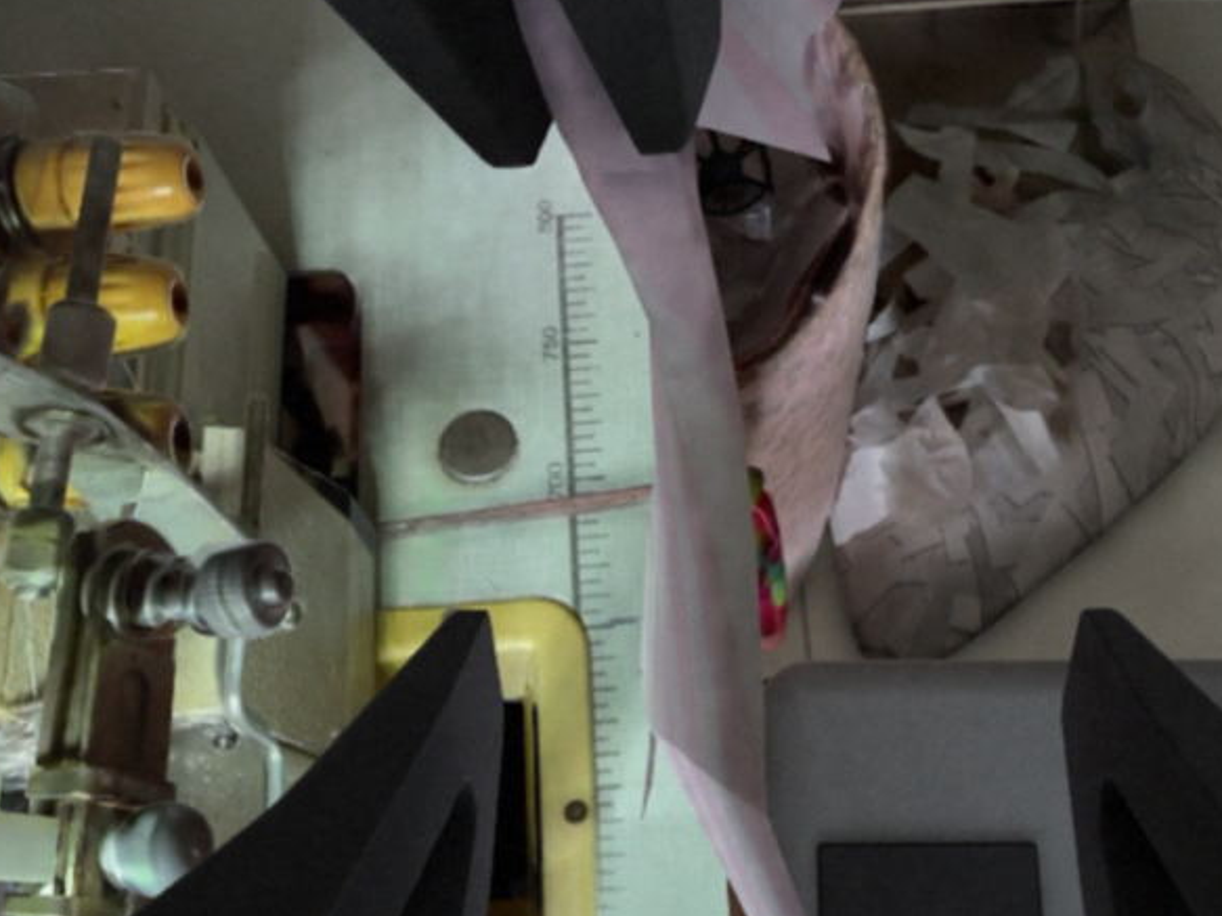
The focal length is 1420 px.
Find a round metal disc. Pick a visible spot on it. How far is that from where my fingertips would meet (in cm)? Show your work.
Where the fingertips would meet: at (784, 655), depth ≈ 12.9 cm
Round metal disc: at (472, 453), depth ≈ 46.1 cm
Forward = object depth - fingertip depth = 46.1 - 12.9 = 33.2 cm
Right of the fingertips ≈ -9.2 cm
Down from the fingertips ≈ -2.7 cm
Straight-line distance = √(forward² + right² + down²) = √(33.2² + (-9.2)² + (-2.7)²) = 34.6 cm
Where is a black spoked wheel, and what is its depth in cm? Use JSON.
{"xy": [751, 204], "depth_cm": 75.6}
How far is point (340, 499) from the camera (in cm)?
40.1
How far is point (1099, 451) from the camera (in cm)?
119.3
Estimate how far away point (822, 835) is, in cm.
96.1
